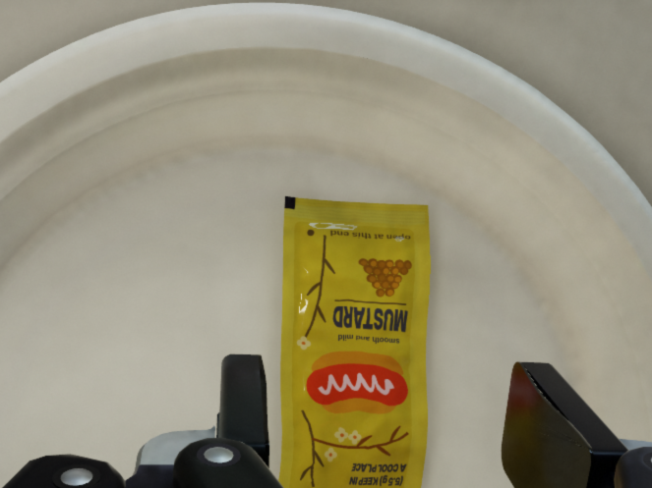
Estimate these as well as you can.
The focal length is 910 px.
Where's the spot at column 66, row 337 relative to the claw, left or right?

Left.

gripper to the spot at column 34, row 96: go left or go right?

Left.

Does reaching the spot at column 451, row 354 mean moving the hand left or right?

Right.

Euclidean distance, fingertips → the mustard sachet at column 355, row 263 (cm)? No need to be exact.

7 centimetres.

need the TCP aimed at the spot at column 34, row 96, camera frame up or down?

Up.

